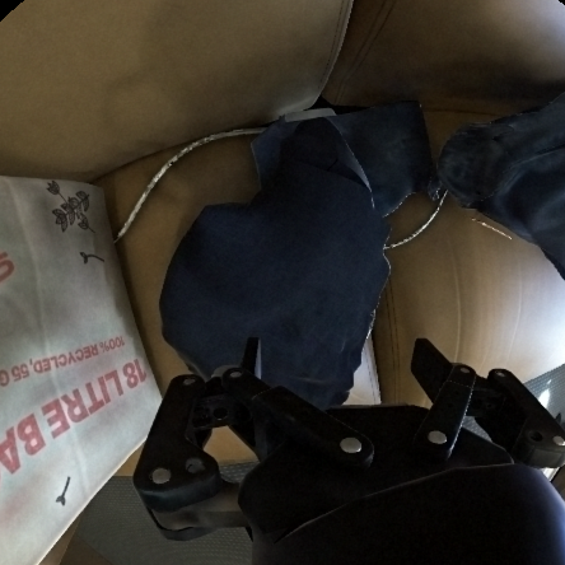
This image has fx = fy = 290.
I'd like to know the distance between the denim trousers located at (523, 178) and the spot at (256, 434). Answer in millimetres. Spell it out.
Two hundred ninety-one millimetres

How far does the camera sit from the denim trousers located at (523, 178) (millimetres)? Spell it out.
One hundred ninety millimetres

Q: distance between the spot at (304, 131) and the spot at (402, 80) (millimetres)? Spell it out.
One hundred thirty millimetres

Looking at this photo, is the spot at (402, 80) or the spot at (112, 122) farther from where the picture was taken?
The spot at (402, 80)

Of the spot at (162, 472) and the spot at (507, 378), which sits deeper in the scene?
The spot at (507, 378)

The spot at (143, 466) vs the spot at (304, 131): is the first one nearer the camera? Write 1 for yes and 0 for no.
1

